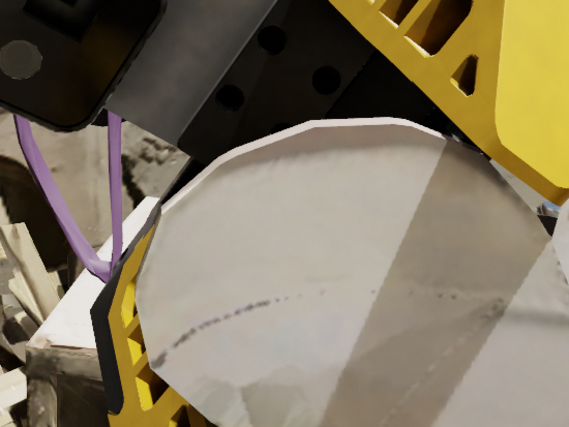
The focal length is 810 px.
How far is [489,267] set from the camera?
0.391 ft

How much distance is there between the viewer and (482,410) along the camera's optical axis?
127mm

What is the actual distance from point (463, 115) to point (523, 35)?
1.4cm

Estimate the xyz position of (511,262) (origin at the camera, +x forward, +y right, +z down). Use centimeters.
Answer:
(11.9, 3.3, 0.7)

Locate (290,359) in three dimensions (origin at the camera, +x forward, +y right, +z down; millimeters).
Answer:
(124, 1, 22)

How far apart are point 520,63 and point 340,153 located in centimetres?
2.7

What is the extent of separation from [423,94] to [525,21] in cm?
7.1

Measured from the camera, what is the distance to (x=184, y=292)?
120mm

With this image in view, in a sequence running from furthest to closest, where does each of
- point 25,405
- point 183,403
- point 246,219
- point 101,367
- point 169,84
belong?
point 25,405
point 169,84
point 101,367
point 183,403
point 246,219

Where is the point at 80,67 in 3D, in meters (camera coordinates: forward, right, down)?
(0.170, -0.043, -0.031)

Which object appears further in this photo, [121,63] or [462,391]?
[121,63]

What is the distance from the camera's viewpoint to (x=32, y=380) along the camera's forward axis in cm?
58.2

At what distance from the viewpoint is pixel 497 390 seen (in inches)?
4.97

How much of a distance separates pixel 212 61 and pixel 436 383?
0.344 ft

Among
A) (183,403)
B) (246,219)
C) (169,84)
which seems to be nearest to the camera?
(246,219)

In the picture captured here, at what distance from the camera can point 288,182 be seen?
114mm

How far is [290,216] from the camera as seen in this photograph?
0.116 m

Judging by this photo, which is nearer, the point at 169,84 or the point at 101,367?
the point at 101,367

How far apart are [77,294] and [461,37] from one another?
57.0cm

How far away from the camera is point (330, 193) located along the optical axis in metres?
0.115

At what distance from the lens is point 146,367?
15.2 centimetres

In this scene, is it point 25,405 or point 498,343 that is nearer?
point 498,343

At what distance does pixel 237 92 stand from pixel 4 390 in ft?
2.650
